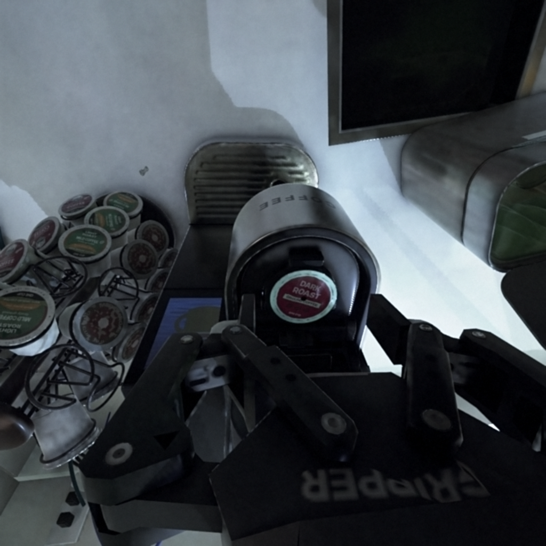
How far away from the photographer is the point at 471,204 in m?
0.311

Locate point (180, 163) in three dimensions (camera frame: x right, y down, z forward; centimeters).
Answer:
(-14.1, -16.7, 44.4)

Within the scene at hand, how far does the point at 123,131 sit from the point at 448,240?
577mm

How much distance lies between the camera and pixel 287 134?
1.407 ft

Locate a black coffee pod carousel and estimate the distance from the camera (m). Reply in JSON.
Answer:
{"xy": [15, 421], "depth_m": 0.219}

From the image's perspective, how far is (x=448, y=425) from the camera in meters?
0.069

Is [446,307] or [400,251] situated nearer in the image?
[400,251]

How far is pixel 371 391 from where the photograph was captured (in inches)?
3.54

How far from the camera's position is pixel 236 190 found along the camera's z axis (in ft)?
1.417

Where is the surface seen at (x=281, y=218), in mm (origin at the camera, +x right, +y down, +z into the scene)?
(6, -38, 204)

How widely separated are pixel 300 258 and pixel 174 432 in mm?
145

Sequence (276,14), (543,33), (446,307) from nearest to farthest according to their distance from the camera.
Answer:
1. (276,14)
2. (543,33)
3. (446,307)

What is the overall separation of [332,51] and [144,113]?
266 millimetres

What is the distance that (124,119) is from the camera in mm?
407

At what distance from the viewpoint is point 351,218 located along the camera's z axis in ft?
1.674

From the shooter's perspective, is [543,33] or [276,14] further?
[543,33]

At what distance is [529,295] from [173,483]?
361 millimetres

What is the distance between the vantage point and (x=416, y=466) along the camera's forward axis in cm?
6.6
